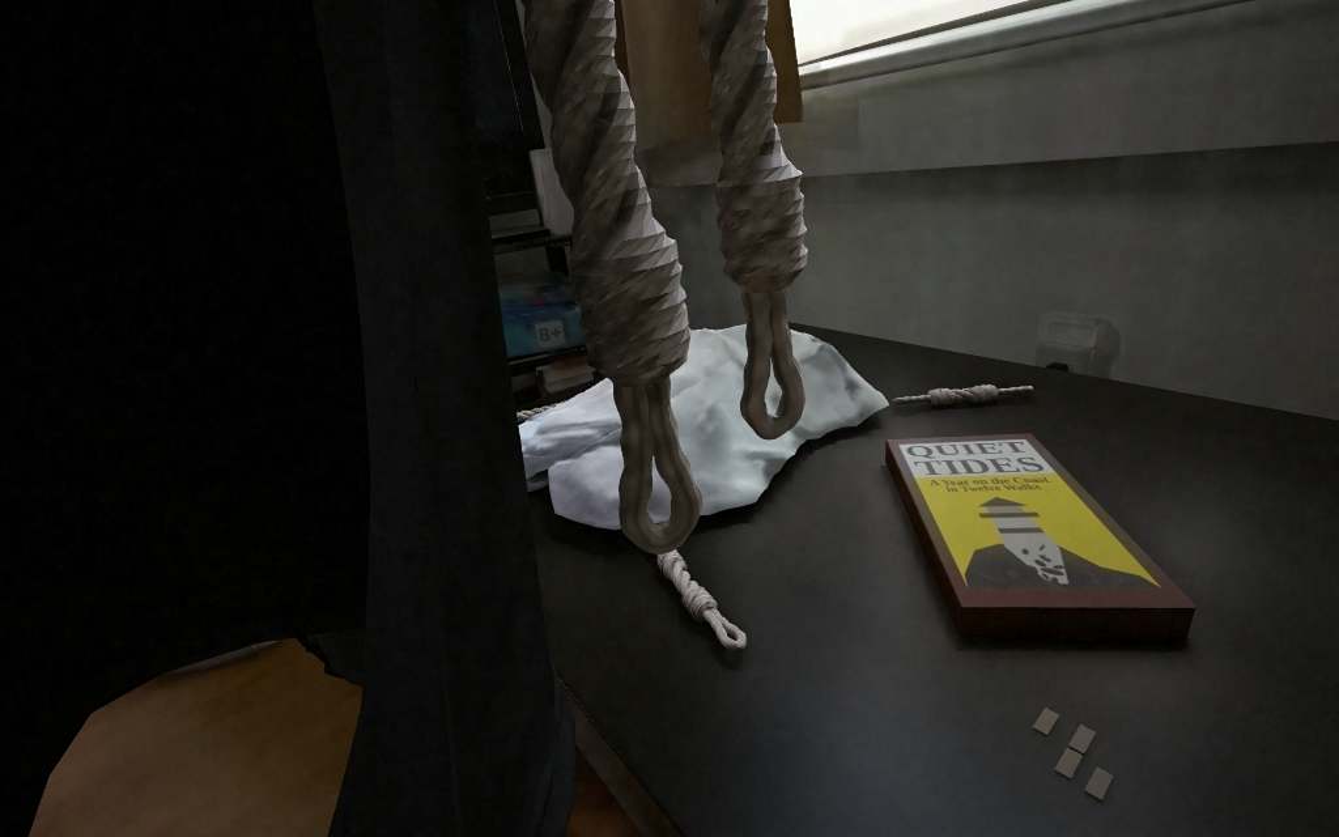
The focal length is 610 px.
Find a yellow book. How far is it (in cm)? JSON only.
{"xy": [1051, 543], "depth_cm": 34.1}
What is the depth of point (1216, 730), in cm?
25.2
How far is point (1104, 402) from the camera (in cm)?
53.3
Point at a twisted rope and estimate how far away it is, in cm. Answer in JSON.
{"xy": [582, 103], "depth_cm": 7.1}
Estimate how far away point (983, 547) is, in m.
0.344
